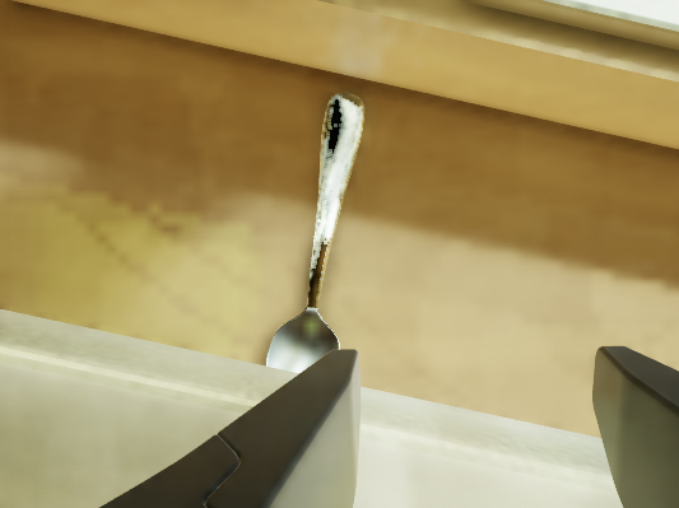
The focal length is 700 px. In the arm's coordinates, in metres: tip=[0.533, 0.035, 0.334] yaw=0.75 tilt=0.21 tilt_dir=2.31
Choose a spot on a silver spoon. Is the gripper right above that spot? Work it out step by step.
Silver spoon: pixel (289, 353)
Going straight down, the gripper lands at: (429, 232)
Gap right in the picture ≈ -0.073 m
Gap up in the picture ≈ -0.061 m
Picture right, in the arm's axes = (cos(yaw), sin(yaw)) = (cos(0.75), sin(0.75)) = (0.732, 0.682)
Picture up, in the arm's axes = (-sin(yaw), cos(yaw)) = (-0.682, 0.732)
Move = gap right × picture right + gap up × picture up = -0.073 × (0.732, 0.682) + (-0.061) × (-0.682, 0.732) = (-0.012, -0.094) m
New position = tip + move = (0.533, 0.035) + (-0.012, -0.094) = (0.521, -0.059) m
Distance to move = √((-0.012)² + (-0.094)²) = 0.095 m
Lined up (within 0.02 m)? 0.095 ≥ 0.02, so no
